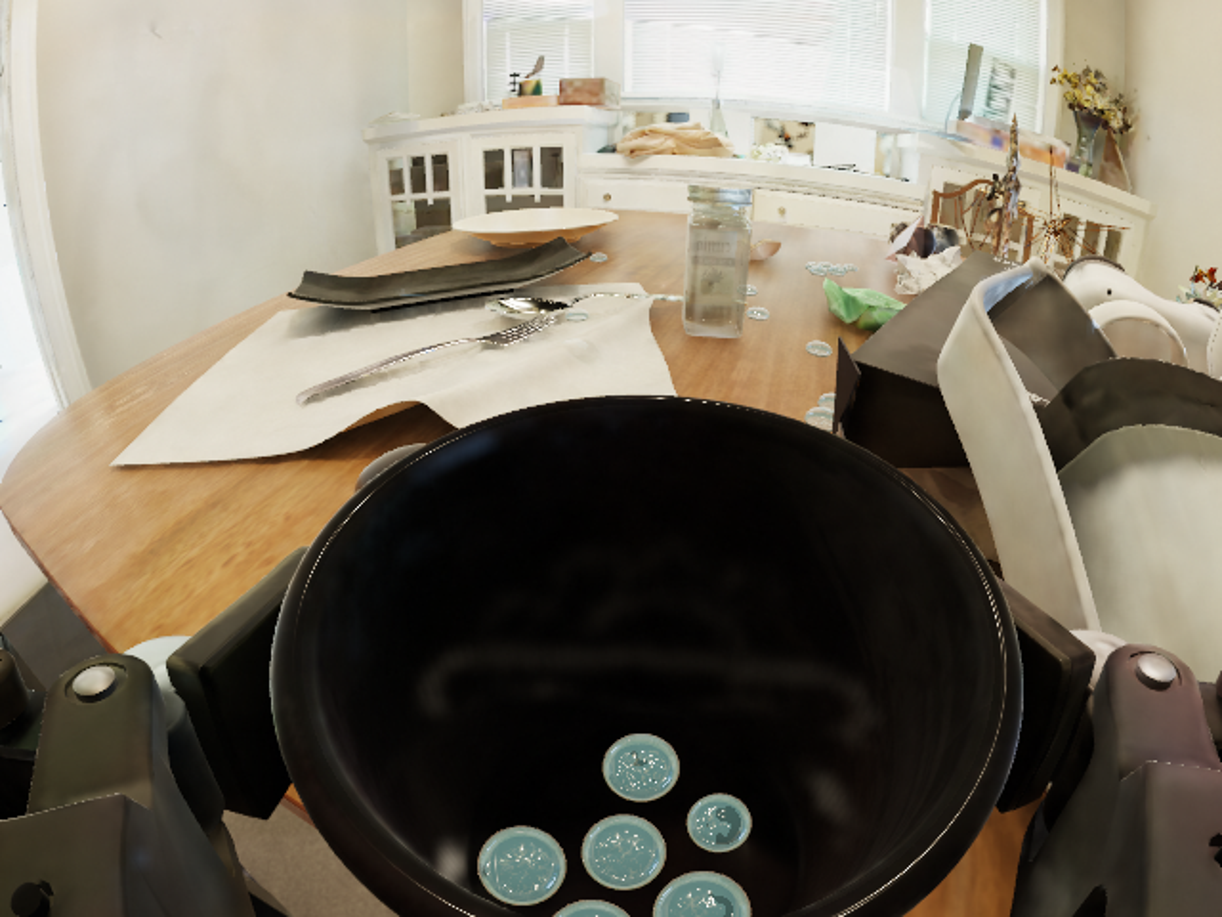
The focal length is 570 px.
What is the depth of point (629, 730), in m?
0.135
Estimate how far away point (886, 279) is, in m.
0.585
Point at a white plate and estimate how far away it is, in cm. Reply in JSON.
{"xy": [518, 226], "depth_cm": 76.6}
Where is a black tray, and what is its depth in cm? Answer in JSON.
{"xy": [403, 285], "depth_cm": 48.9}
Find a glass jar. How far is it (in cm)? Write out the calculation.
Location: (728, 277)
Edge pixels: (685, 268), (748, 273)
Apparent size = √((748 - 685)² + (273 - 268)²) = 63 px
True size ≈ 4.2 cm
Distance = focal length × true size / apparent size = 570 × 4.2 / 63 = 38.0 cm
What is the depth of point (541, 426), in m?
0.087
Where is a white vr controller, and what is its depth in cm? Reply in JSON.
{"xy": [1127, 308], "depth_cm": 23.0}
